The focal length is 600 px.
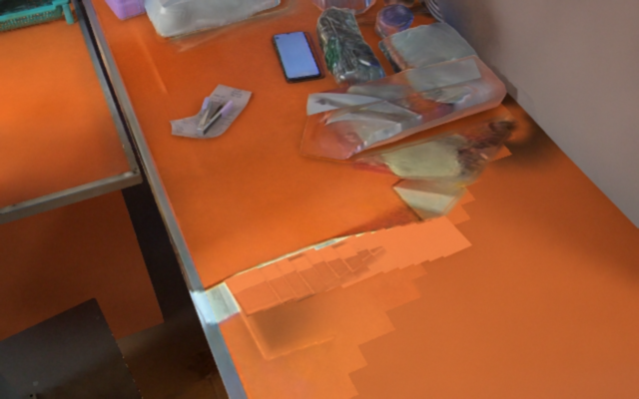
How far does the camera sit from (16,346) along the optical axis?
142.0 cm

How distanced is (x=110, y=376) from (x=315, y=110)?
2.532ft

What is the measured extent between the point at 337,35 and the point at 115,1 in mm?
539

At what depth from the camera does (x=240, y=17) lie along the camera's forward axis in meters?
1.468

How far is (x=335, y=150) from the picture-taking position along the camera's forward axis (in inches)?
46.39

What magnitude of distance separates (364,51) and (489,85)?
0.272 metres

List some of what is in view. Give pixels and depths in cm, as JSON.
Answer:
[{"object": "black phone", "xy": [289, 55], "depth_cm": 137.5}, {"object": "tall teal plastic rack", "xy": [52, 7], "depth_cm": 154.3}, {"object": "paper receipt", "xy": [221, 95], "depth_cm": 128.9}, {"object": "dark green pack", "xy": [339, 23], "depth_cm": 135.6}]

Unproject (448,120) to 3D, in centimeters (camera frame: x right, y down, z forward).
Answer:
(26.8, -16.5, 125.5)

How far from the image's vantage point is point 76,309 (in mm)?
1487

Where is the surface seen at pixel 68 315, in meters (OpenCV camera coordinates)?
(-0.613, 0.284, 1.476)

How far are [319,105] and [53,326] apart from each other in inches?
33.40

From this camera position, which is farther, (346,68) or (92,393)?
(92,393)

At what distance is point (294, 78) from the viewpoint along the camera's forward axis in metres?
1.325

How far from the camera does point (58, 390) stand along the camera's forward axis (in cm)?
135.7

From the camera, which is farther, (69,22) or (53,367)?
(69,22)

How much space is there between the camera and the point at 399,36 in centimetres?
137.2

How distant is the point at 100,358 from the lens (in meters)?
1.409

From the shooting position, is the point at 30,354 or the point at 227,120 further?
the point at 30,354
